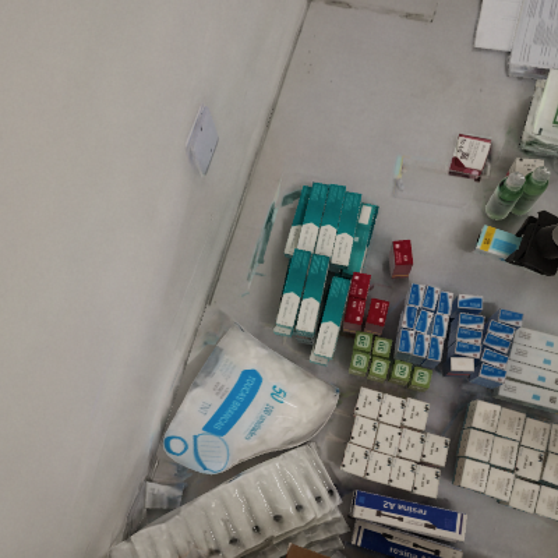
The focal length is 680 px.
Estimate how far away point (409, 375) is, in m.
1.262
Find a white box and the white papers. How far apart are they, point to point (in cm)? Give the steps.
White box: pixel (550, 476), depth ≈ 116.9 cm
White papers: pixel (490, 35), depth ≈ 147.8 cm
Difference in the image plane ≈ 86.8 cm
Depth difference = 147.8 − 116.9 = 30.9 cm
Total distance = √(difference in the image plane² + depth difference²) = √(86.8² + 30.9²) = 92.1 cm
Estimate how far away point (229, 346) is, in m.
1.333
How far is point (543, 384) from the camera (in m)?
1.247
